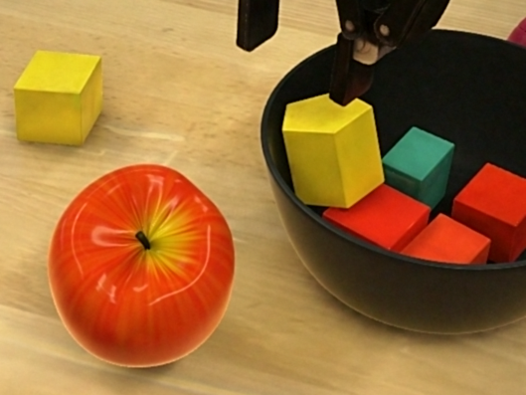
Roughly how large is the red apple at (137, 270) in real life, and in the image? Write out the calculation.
True span ~ 7.9 cm
Opposite edges: (72, 336), (209, 199)
Span in pixels = sqrt((209 - 72)**2 + (336 - 199)**2) = 194 px
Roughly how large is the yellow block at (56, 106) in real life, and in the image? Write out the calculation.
True span ~ 4.6 cm
Opposite edges: (53, 143), (61, 52)
Span in pixels = sqrt((61 - 53)**2 + (143 - 52)**2) = 91 px
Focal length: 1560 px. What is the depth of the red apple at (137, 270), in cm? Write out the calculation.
Depth = focal length * true span / span in pixels = 1560 * 7.9 / 194 = 63.5 cm
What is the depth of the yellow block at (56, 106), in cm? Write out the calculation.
Depth = focal length * true span / span in pixels = 1560 * 4.6 / 91 = 78.9 cm
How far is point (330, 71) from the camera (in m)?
0.751
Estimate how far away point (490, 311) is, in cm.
67.3
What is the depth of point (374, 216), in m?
0.709
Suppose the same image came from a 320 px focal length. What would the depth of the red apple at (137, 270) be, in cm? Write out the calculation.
Depth = focal length * true span / span in pixels = 320 * 7.9 / 194 = 13.0 cm
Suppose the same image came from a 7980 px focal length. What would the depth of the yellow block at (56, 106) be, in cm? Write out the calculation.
Depth = focal length * true span / span in pixels = 7980 * 4.6 / 91 = 403.4 cm
